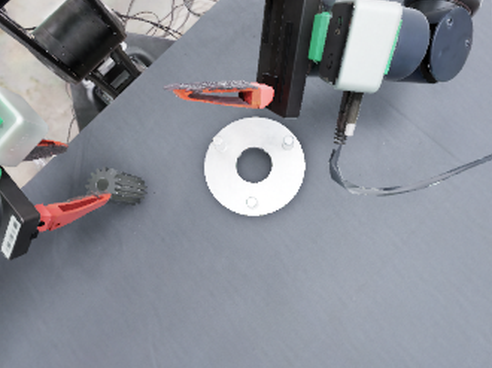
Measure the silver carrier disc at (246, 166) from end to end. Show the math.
Physical size ≈ 13.6 cm
Edges: (204, 166), (303, 166)
Size in the image = 303 - 204 = 99 px
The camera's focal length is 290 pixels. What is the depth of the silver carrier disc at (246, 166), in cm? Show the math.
Depth = focal length * physical size / size in the image = 290 * 13.6 / 99 = 39.8 cm
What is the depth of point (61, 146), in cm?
30.9
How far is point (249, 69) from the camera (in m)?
0.44
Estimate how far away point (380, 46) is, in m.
0.14
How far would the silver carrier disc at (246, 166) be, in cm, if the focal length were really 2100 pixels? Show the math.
Depth = focal length * physical size / size in the image = 2100 * 13.6 / 99 = 288.5 cm
